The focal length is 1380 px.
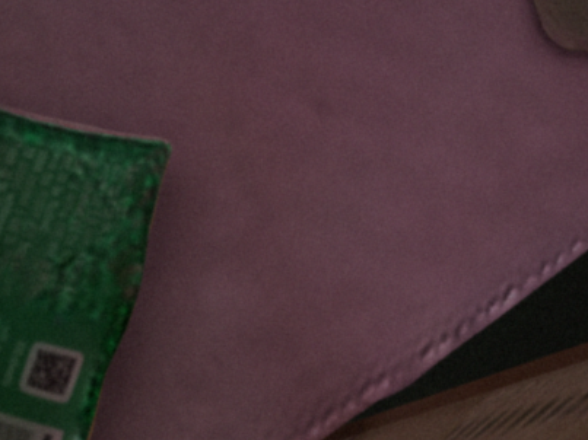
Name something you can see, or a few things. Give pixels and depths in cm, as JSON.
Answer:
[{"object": "green tissue packet", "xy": [9, 303], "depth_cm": 48.0}]

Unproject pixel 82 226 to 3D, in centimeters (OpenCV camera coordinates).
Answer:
(-7.6, 0.2, 49.4)

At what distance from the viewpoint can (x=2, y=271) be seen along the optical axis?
482mm

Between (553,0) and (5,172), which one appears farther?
(553,0)

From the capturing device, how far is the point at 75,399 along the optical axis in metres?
0.479

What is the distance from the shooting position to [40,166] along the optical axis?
0.496 meters

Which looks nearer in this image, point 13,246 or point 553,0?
point 13,246

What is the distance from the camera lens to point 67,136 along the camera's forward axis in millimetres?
503

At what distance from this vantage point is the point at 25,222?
1.605 feet

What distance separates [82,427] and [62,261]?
0.059m

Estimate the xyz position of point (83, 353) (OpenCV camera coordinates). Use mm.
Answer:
(-74, 47, 483)

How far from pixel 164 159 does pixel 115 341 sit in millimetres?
71

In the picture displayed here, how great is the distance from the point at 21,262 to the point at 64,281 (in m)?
0.017

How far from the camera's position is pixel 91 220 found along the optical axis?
0.495 metres

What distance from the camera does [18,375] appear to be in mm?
475

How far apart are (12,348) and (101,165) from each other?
2.92 inches

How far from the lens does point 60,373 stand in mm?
479
